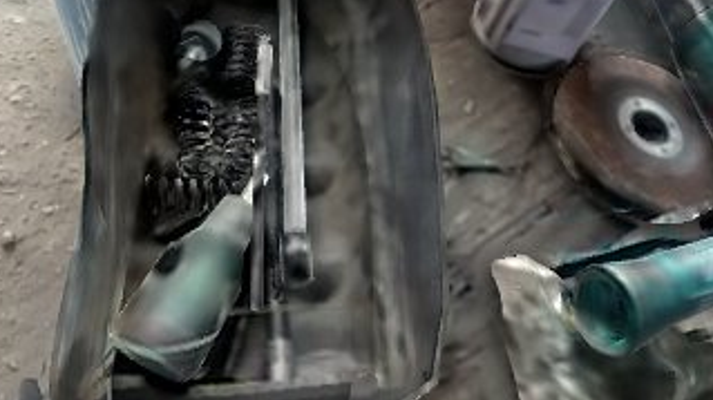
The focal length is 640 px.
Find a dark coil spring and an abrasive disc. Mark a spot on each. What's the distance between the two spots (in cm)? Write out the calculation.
Dark coil spring: pixel (206, 146), depth ≈ 29.9 cm
Abrasive disc: pixel (642, 115), depth ≈ 36.2 cm
Gap in the image plane ≈ 23.5 cm
Depth gap = 36.2 − 29.9 = 6.3 cm
Total distance = √(gap in the image plane² + depth gap²) = √(23.5² + 6.3²) = 24.3 cm
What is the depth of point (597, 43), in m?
0.395
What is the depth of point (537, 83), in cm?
37.4
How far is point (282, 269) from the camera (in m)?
0.284
